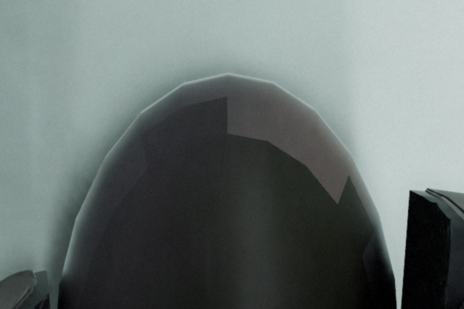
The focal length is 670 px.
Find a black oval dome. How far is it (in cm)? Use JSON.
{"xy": [240, 215], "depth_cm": 9.8}
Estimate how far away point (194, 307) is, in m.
0.10
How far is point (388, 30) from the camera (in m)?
0.14
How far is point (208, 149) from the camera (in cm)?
10.2
